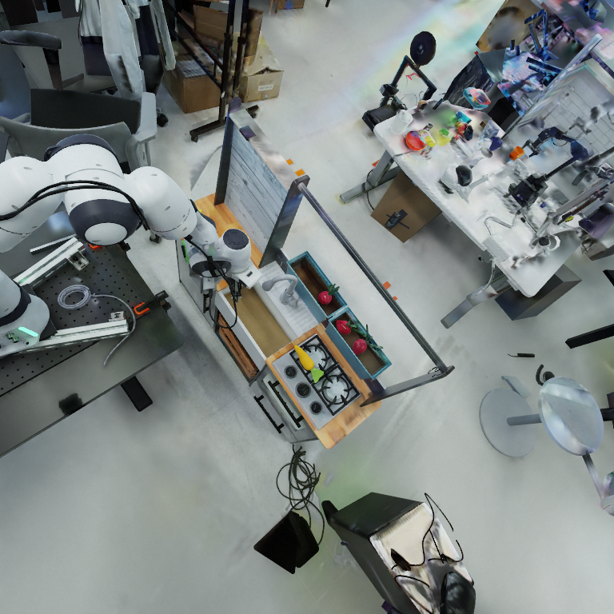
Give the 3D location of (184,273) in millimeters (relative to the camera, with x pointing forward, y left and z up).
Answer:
(1799, 597, 165)

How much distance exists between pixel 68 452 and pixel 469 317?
232.8cm

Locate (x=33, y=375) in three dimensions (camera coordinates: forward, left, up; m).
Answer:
(1.010, 0.748, -0.187)

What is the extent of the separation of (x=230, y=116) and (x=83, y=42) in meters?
1.056

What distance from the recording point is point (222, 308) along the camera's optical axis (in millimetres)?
1506

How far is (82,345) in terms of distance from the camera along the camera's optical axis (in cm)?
107.0

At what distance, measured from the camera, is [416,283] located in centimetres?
242.5

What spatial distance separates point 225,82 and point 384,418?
2093mm

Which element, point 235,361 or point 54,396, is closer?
point 54,396

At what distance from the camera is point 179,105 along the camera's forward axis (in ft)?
7.962

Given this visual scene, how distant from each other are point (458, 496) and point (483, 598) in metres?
0.451

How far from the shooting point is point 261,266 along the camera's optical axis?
1507 millimetres

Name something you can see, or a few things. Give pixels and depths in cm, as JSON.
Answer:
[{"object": "oven drawer", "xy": [275, 415], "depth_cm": 173.9}]

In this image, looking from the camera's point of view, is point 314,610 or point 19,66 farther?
point 19,66

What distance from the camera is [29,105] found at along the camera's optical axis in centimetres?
203.7

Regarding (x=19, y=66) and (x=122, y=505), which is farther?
(x=19, y=66)

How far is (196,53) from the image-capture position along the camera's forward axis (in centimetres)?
233.0

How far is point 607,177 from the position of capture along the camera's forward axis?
1729mm
